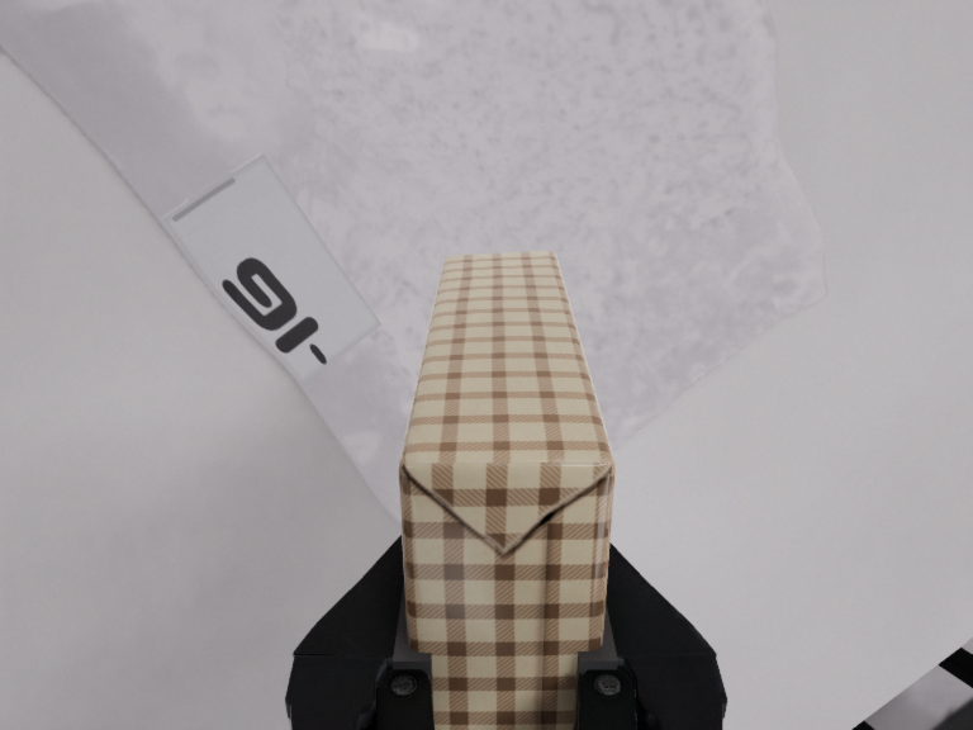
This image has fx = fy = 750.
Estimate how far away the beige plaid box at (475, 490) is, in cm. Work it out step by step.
Real size ≈ 3.0 cm
Edge pixels: (399, 490), (613, 490)
Size in pixels = 613 − 399 = 214 px
Distance from the camera = focal length × real size ÷ size in pixels = 750 × 3.0 ÷ 214 = 10.5 cm
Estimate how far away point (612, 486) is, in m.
0.108
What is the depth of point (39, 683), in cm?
24.9
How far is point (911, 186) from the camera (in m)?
0.357
